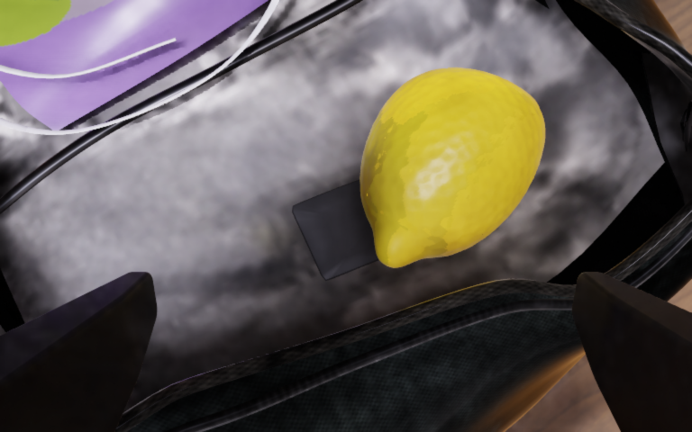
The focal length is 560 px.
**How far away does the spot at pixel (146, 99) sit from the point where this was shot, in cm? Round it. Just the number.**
23

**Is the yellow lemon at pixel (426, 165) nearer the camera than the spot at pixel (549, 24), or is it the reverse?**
yellow lemon at pixel (426, 165)

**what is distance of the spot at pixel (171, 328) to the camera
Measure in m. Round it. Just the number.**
0.22

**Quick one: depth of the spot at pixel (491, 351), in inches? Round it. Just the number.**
7

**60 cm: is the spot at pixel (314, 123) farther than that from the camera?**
no

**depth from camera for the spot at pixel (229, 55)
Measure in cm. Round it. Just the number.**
24

